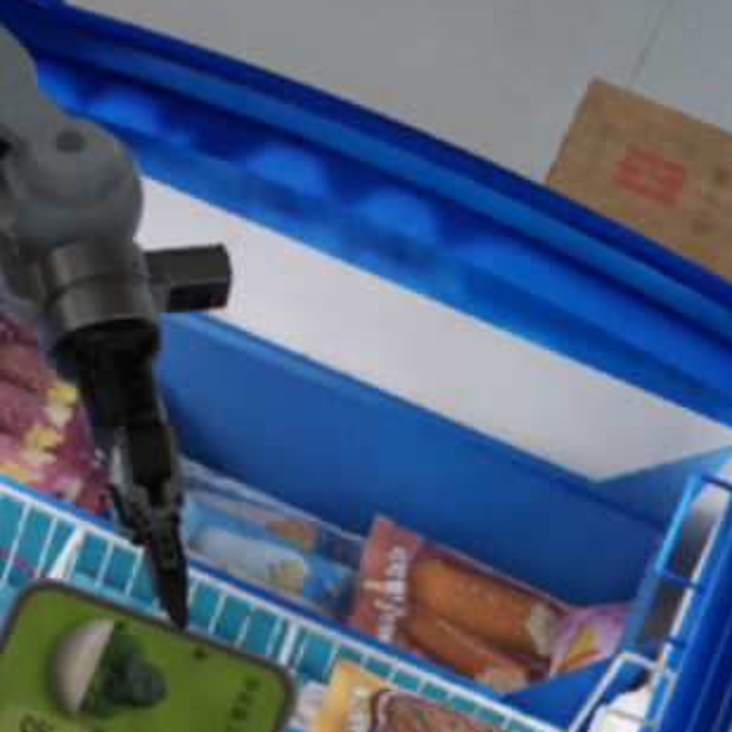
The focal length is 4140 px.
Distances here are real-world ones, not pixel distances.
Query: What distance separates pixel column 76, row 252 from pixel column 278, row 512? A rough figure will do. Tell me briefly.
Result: Just about 2 feet.
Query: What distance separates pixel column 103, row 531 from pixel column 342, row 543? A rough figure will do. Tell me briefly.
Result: Just about 1 foot.
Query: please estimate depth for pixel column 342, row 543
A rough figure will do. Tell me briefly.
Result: 11 feet.
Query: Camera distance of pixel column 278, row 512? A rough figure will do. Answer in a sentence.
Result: The depth is 11 feet.
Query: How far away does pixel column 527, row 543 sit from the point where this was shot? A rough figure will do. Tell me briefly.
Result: Close to 11 feet.
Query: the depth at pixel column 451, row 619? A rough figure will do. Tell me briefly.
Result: Depth: 10 feet.
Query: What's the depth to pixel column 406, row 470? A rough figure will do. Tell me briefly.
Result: 11 feet.
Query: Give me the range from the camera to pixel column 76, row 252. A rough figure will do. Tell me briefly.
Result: 8 feet or so.
